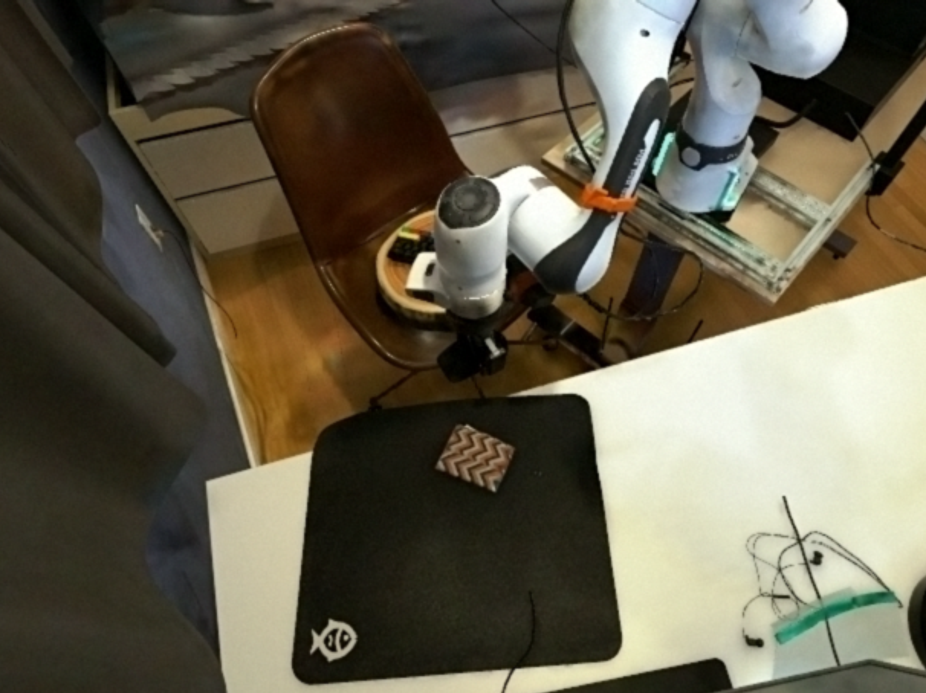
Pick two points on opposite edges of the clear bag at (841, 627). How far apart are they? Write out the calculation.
Physical size ≈ 18.5 cm
Endpoints: (777, 639), (901, 617)
Size in the image = √((901 − 777)² + (639 − 617)²) = 126 px
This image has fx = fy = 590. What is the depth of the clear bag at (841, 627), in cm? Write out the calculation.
Depth = focal length × physical size ÷ size in the image = 590 × 18.5 ÷ 126 = 86.6 cm
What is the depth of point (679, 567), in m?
0.88
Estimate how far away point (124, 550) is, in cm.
69.3
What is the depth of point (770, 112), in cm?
134.6
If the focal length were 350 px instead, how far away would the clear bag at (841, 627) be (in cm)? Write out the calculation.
Depth = focal length × physical size ÷ size in the image = 350 × 18.5 ÷ 126 = 51.4 cm
